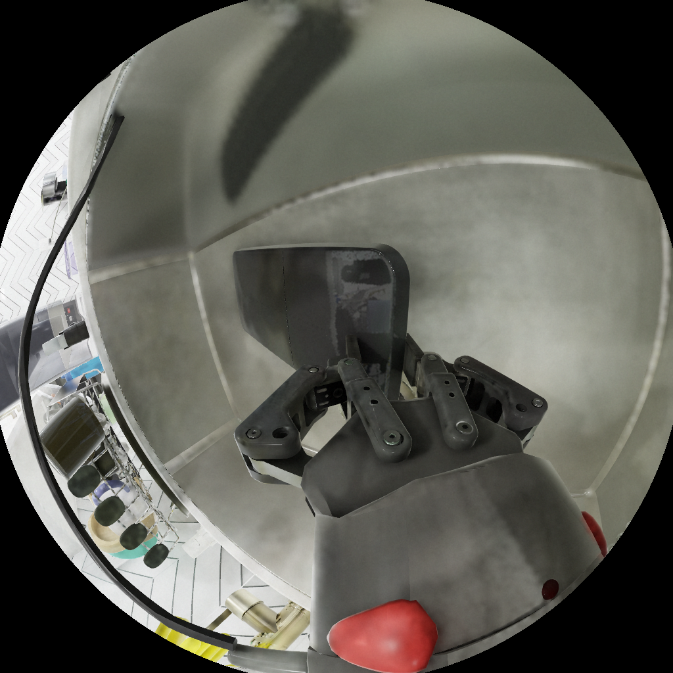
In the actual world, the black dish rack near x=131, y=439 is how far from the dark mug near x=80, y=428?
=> 9.6 cm
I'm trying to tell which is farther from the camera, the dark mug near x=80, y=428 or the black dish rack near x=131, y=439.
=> The black dish rack
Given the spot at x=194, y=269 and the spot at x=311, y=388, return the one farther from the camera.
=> The spot at x=194, y=269
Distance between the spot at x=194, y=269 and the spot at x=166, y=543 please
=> 61.5 cm
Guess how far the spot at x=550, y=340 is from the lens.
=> 16.3 cm
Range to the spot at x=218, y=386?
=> 47.4 cm
